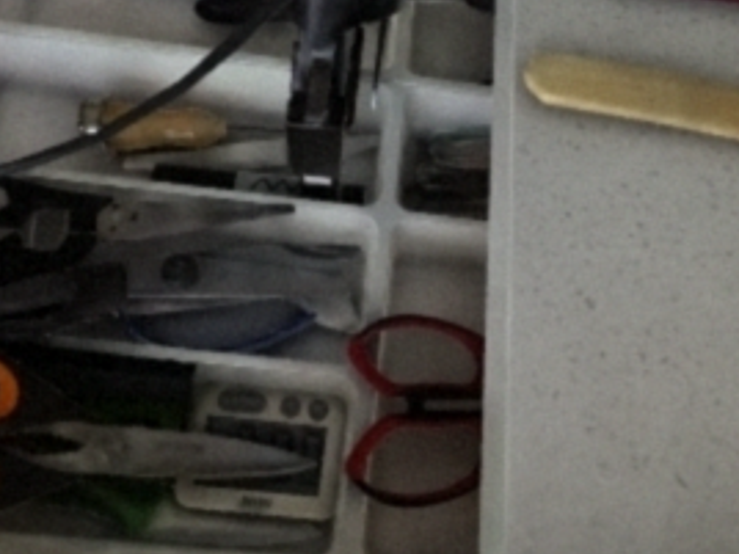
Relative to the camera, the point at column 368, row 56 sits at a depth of 46.8 cm.
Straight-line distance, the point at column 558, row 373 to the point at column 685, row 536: 6.4 cm.
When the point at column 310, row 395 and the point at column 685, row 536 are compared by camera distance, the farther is the point at column 310, row 395.
